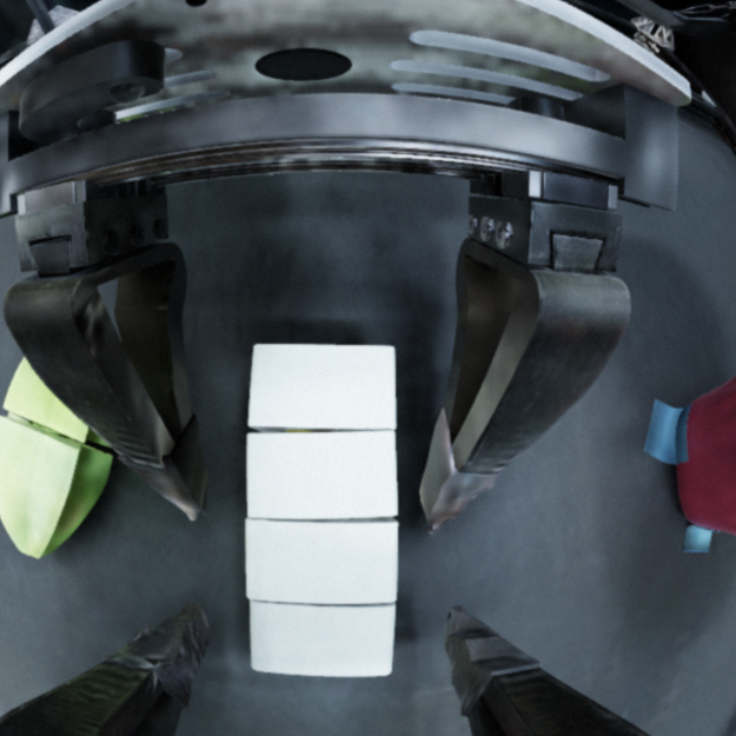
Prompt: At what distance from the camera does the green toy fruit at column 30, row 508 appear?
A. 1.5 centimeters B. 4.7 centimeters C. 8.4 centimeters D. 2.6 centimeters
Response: C

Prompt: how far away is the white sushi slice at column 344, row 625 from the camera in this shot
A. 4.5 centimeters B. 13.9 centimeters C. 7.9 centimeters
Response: C

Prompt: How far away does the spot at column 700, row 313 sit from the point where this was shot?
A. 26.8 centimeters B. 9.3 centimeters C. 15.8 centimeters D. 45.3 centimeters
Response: C

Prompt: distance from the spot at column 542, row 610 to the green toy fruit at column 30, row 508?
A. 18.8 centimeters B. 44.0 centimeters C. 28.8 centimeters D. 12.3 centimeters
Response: A

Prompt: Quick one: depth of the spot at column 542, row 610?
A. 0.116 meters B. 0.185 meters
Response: A

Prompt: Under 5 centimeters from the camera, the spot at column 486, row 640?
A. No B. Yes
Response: A

